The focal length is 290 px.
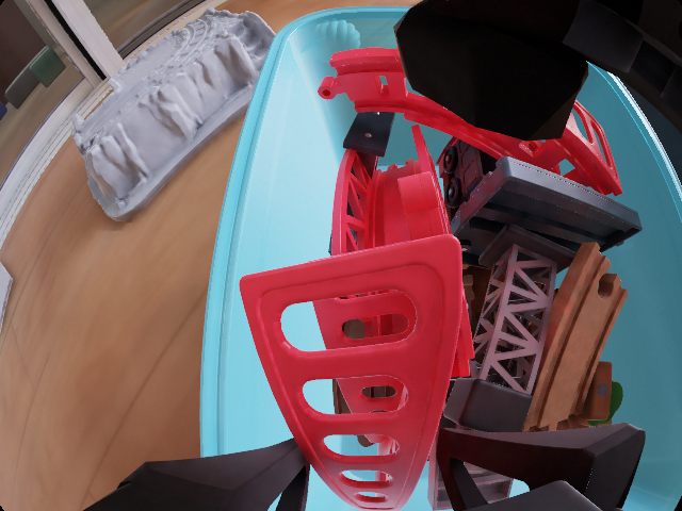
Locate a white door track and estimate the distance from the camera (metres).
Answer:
(43,159), 0.359 metres

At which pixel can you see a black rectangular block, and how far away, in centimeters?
[371,136], 16.4 centimeters

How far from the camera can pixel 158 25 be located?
1.429ft

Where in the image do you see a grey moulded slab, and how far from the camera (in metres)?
(226, 68), 0.264 metres

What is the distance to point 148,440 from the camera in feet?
0.60

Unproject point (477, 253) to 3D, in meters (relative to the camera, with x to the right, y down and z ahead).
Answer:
(0.094, -0.001, 0.185)

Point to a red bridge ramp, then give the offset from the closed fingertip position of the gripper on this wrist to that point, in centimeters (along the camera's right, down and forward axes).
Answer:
(412,268), offset (0.1, -7.2, -4.0)

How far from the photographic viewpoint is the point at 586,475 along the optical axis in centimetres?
2.6

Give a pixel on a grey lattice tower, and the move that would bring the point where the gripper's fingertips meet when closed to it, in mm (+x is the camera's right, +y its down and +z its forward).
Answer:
[533, 262], offset (83, -71, 28)

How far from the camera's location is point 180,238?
248 millimetres

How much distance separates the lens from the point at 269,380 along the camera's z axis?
67 millimetres

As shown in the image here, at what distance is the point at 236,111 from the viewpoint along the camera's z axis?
285 mm

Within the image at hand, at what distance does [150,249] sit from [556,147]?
1.083 feet

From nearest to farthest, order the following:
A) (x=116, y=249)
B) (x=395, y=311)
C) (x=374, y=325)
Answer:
1. (x=395, y=311)
2. (x=374, y=325)
3. (x=116, y=249)

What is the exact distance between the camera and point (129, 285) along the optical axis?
23.7 centimetres

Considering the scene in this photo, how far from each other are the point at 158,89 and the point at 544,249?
0.35m

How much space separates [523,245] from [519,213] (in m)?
0.02

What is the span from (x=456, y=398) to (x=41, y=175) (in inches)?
28.67

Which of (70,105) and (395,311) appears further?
(70,105)

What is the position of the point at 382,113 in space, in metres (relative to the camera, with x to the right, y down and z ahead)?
(0.028, -0.098, 0.183)

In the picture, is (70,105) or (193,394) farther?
(70,105)

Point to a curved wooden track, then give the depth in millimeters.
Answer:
[571,307], 102 millimeters

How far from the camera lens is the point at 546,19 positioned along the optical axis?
1.0cm
